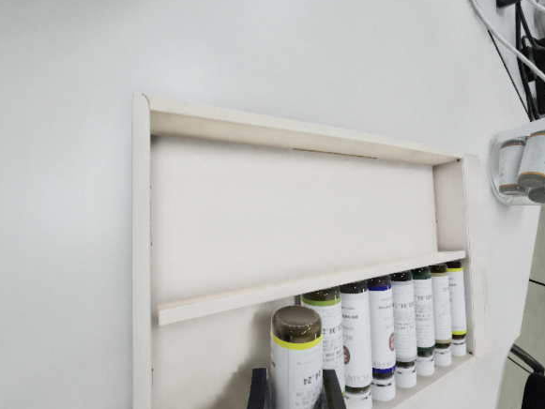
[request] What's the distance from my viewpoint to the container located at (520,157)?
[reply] 0.256 m.
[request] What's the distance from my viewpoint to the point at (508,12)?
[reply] 0.345 m.
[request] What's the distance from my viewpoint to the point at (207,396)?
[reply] 0.123 m.
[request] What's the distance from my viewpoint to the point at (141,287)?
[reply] 0.089 m.
